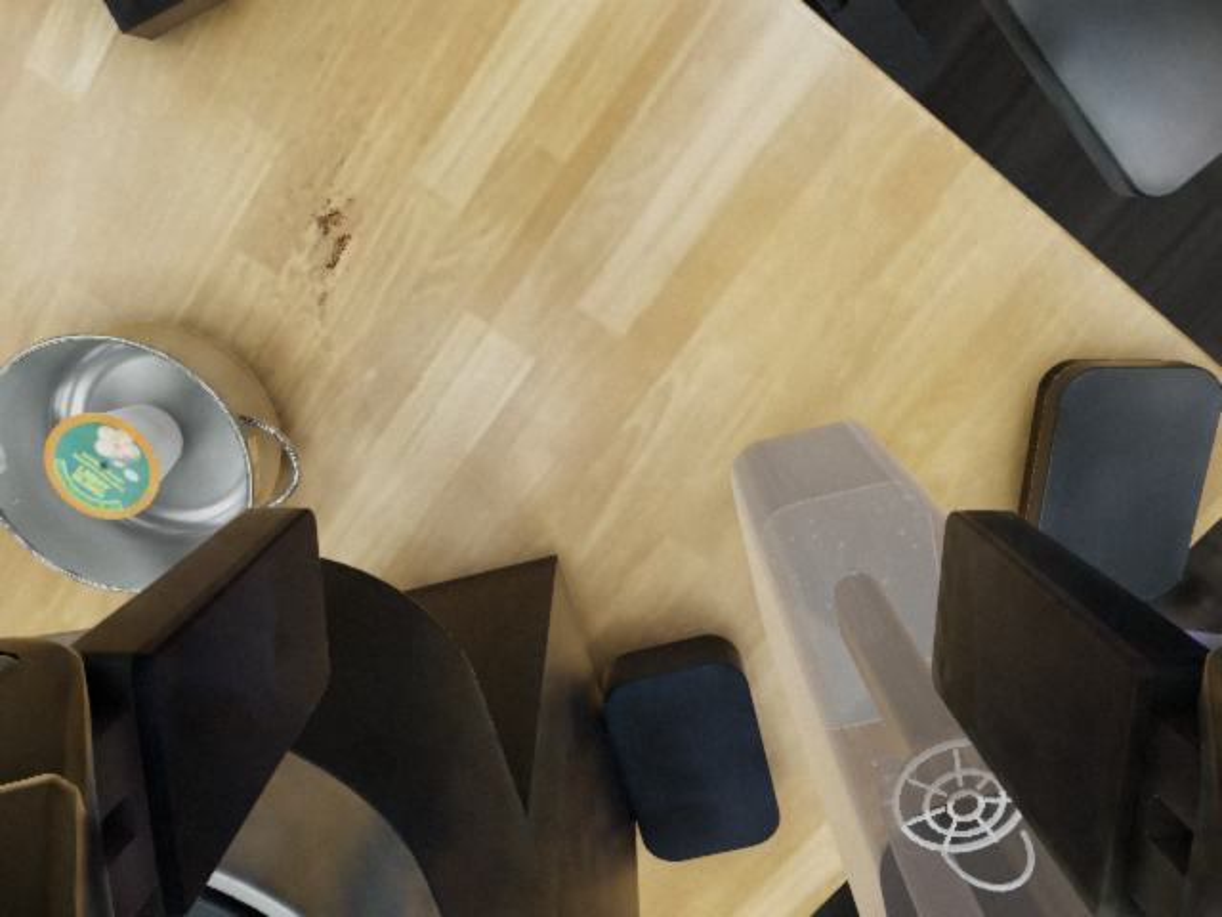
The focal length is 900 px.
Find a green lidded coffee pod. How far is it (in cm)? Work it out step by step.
Location: (81, 449)
Opposite edges: (108, 413), (123, 517)
Size in pixels = sqrt((123 - 108)**2 + (517 - 413)**2) = 105 px
Actual size ~ 4.9 cm
Depth = focal length * actual size / size in pixels = 900 * 4.9 / 105 = 42.0 cm
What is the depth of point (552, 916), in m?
0.286
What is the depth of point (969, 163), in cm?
40.8
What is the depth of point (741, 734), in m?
0.470
